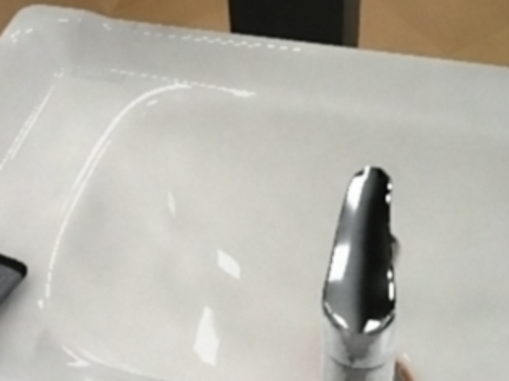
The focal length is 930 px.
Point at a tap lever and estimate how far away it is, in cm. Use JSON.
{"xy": [370, 286], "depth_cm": 48.4}
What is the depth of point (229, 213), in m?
0.885
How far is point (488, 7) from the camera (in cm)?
219.5
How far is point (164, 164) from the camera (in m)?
0.879
